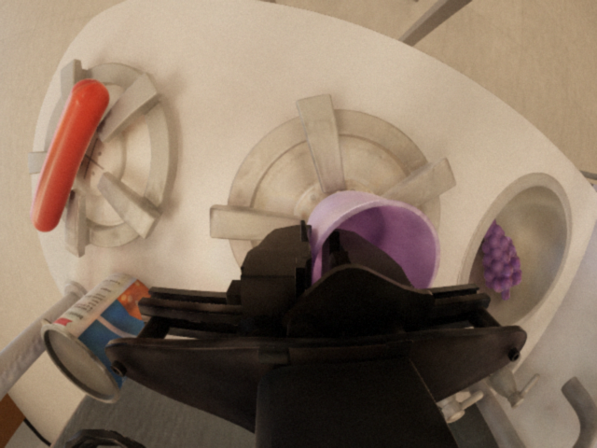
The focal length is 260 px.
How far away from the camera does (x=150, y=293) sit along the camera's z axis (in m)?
0.064

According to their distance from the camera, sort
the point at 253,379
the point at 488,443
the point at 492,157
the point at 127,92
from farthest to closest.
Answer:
the point at 488,443 → the point at 492,157 → the point at 127,92 → the point at 253,379

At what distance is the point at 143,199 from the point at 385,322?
0.475ft

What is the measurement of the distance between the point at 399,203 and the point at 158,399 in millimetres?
285

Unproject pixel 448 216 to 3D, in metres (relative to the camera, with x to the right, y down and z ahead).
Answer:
(0.101, -0.005, 0.154)

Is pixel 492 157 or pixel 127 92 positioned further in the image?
pixel 492 157

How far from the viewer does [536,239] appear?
0.196m

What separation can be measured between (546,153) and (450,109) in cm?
10.9

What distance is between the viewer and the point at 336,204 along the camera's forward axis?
0.321 ft

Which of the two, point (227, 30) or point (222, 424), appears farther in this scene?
point (222, 424)

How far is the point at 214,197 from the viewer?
151 millimetres

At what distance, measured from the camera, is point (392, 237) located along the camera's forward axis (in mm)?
123

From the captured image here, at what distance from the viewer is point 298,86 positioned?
0.434 ft

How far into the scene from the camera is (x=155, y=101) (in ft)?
0.383

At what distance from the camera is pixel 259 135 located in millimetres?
141

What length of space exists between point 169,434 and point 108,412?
0.065 meters

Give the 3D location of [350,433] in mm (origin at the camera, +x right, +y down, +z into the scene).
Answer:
(7, 26, 25)
